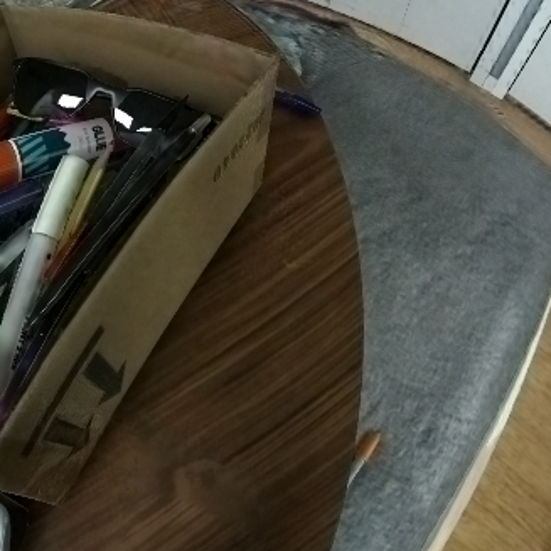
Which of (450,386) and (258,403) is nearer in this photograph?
(258,403)

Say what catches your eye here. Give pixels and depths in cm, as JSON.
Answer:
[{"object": "dark grey pointed rod", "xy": [155, 171], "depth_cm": 22.7}, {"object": "sunglasses", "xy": [69, 93], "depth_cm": 24.1}]

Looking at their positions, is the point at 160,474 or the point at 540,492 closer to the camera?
the point at 160,474

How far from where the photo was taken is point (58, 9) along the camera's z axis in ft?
0.77

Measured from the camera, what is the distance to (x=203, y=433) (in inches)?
9.35

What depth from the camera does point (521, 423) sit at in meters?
1.24

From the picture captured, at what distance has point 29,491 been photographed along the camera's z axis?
164mm

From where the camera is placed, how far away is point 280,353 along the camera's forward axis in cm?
26.2

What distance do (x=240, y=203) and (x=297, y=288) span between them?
0.207 ft

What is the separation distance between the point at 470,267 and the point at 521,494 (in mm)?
775

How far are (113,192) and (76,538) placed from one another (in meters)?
0.18

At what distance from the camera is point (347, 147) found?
3.218 ft

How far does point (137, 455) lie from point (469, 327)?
758 millimetres

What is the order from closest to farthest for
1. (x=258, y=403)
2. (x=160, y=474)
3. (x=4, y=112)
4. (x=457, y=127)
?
1. (x=160, y=474)
2. (x=258, y=403)
3. (x=4, y=112)
4. (x=457, y=127)

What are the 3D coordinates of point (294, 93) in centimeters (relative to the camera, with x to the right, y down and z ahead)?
(1.7, -14.8, 35.7)

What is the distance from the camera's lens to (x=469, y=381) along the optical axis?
2.585 ft

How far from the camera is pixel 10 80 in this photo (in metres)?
0.29

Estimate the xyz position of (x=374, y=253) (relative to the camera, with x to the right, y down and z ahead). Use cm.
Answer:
(18.6, -4.5, 86.1)
